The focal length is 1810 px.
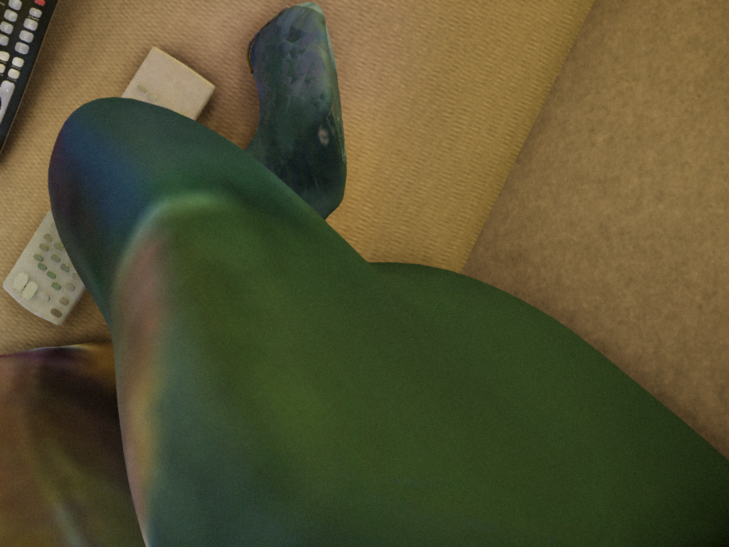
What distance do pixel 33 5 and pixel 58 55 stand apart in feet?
0.148

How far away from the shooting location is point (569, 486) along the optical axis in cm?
94.8

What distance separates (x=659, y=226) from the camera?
120.1cm

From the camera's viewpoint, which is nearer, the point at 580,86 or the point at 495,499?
the point at 495,499

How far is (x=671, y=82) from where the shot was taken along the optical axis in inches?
47.93

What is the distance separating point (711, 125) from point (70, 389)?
451 millimetres

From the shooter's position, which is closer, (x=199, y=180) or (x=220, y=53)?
(x=199, y=180)

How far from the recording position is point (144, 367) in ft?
2.838

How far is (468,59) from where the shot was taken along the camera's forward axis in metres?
1.240

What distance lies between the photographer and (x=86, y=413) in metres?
1.129

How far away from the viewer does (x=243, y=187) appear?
3.152ft

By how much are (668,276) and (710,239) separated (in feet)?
0.124

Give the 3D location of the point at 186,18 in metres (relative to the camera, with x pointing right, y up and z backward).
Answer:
(-0.117, 0.168, -1.187)

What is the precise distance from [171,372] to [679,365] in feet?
1.447

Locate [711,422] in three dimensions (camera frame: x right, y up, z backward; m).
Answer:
(0.222, -0.095, -1.154)

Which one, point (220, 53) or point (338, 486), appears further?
point (220, 53)

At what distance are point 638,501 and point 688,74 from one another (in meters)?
0.346

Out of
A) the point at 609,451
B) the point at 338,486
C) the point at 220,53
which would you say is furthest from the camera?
the point at 220,53

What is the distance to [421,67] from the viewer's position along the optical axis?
48.14 inches

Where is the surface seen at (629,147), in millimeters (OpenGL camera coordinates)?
(181, 86, -1230)

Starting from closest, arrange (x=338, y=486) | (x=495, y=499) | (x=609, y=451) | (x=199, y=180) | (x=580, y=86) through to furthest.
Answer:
(x=338, y=486) < (x=495, y=499) < (x=199, y=180) < (x=609, y=451) < (x=580, y=86)

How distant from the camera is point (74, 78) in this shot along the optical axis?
121.9cm

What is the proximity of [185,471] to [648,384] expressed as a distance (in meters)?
0.455
